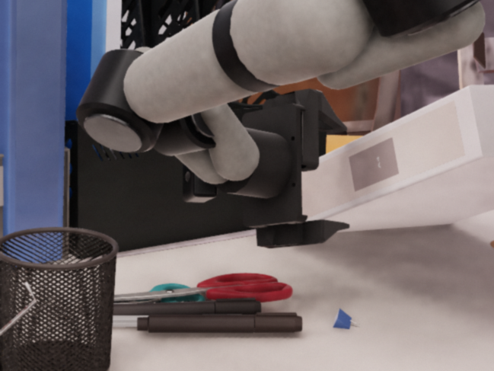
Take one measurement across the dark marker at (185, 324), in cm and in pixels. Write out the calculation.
True span ≈ 9.6 cm
Edge pixels: (137, 324), (254, 324)
Apparent span = 254 - 137 = 117 px
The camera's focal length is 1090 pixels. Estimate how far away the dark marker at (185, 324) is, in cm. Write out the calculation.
Depth = focal length × true span / apparent span = 1090 × 9.6 / 117 = 89.4 cm
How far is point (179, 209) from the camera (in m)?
1.120
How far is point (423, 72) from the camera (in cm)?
269.7
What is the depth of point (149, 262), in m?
1.070
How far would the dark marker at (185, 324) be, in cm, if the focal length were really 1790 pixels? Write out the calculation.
Depth = focal length × true span / apparent span = 1790 × 9.6 / 117 = 146.9 cm
